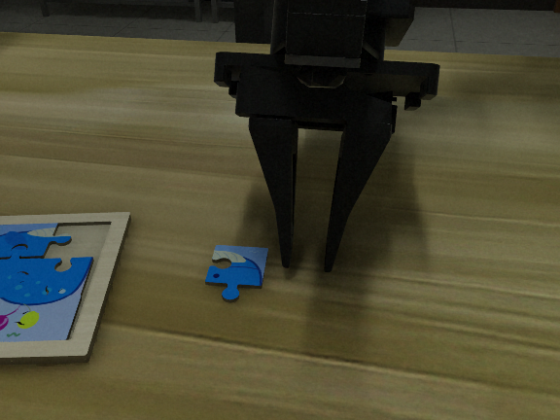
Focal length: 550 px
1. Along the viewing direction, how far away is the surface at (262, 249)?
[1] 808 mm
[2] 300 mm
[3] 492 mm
2
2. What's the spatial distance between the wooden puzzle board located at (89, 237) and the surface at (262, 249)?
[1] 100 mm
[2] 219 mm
1
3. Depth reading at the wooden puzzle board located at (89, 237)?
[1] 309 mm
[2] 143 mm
1
